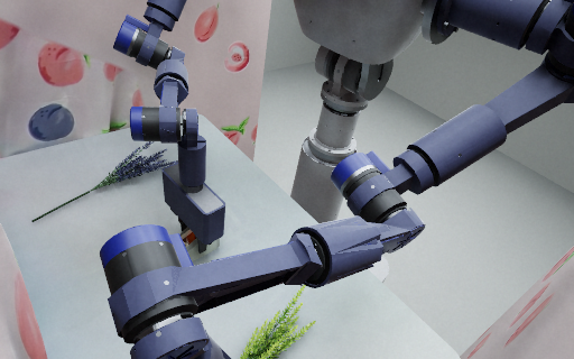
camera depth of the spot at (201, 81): 1.20 metres
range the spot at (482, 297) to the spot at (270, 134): 1.57 metres
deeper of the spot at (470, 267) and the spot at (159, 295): the spot at (470, 267)
